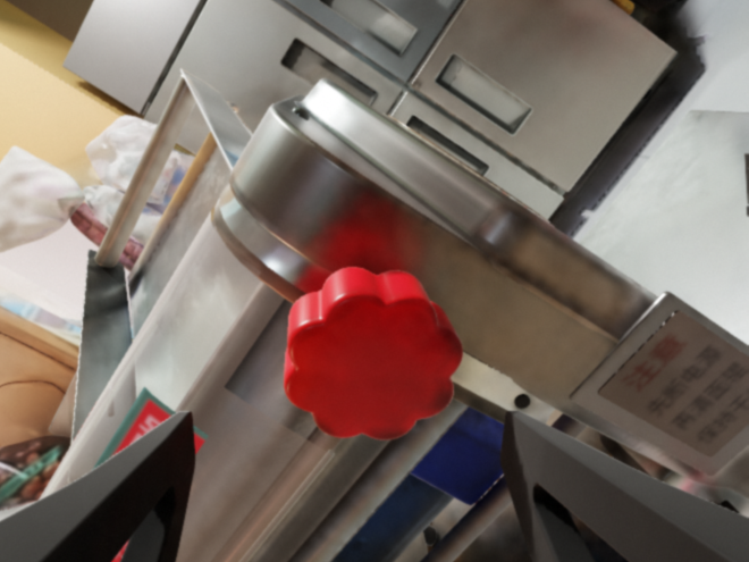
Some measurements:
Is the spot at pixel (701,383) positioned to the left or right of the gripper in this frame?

Right.

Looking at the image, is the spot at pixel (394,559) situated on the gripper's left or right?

Right.

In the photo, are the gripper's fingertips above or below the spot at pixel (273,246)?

Below.

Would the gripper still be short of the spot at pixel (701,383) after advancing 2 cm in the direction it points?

Yes.

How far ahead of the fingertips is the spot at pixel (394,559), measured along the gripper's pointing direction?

19.8 cm.

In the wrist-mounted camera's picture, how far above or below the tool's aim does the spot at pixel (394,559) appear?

28.6 cm down.

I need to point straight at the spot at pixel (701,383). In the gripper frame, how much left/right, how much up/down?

13.0 cm right, then 2.5 cm down.

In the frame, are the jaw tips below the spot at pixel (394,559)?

No.

